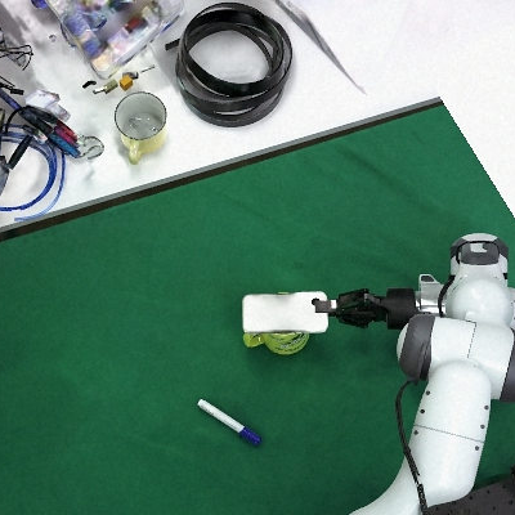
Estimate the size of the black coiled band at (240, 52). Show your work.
Physical size ≈ 19.5 cm
Endpoints: (182, 52), (284, 52)
Apparent size = 284 − 182 = 102 px
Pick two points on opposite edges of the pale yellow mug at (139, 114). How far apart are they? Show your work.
Physical size ≈ 11.6 cm
Endpoints: (132, 93), (153, 151)
Apparent size = √((153 − 132)² + (151 − 93)²) = 62 px
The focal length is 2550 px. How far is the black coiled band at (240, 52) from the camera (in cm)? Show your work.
Depth = focal length × physical size / apparent size = 2550 × 19.5 / 102 = 487.5 cm
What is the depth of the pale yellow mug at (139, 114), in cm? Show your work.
Depth = focal length × physical size / apparent size = 2550 × 11.6 / 62 = 477.1 cm
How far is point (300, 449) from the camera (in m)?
4.493
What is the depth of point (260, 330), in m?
4.449
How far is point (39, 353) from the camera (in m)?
4.573
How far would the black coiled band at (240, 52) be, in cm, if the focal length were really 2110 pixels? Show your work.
Depth = focal length × physical size / apparent size = 2110 × 19.5 / 102 = 403.4 cm
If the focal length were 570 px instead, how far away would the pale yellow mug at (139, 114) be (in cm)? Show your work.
Depth = focal length × physical size / apparent size = 570 × 11.6 / 62 = 106.6 cm
